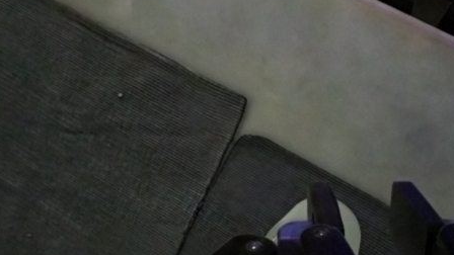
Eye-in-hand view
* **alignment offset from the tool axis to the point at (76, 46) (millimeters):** 245 to the left / 20 up
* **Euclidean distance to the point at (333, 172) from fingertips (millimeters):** 291
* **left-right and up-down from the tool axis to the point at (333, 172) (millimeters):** 36 to the right / 93 down
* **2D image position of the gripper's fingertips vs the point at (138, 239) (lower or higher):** higher
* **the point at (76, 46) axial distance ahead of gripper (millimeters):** 374
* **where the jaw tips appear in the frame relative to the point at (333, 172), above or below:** below
